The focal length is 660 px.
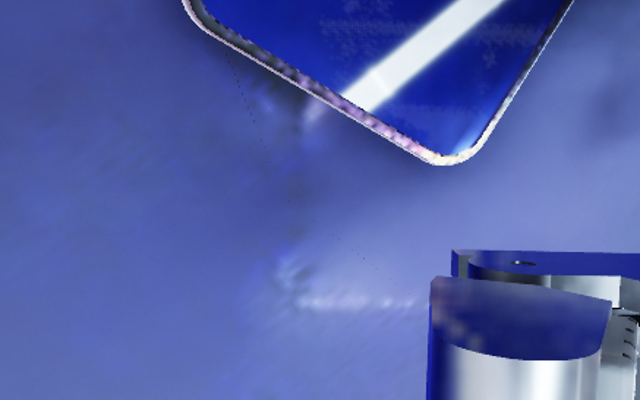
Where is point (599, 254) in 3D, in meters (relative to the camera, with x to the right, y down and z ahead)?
(0.036, 0.007, 0.087)

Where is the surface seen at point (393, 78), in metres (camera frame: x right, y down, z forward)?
(0.015, -0.025, 0.136)

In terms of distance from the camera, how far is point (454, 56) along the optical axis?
0.139 m

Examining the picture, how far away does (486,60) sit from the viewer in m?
0.142

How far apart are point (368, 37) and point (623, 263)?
70 mm

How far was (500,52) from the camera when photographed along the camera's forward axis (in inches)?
5.62

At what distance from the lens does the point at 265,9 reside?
123 mm

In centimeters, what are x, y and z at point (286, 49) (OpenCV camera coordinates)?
(-0.6, -2.9, 12.7)

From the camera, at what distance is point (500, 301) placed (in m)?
0.065

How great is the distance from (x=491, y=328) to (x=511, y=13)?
10.2 cm

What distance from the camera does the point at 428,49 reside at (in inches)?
5.39

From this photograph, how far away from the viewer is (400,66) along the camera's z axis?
0.136 m

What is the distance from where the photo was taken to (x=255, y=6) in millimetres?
122

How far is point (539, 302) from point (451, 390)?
0.059 ft

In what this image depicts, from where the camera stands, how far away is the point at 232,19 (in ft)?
0.397
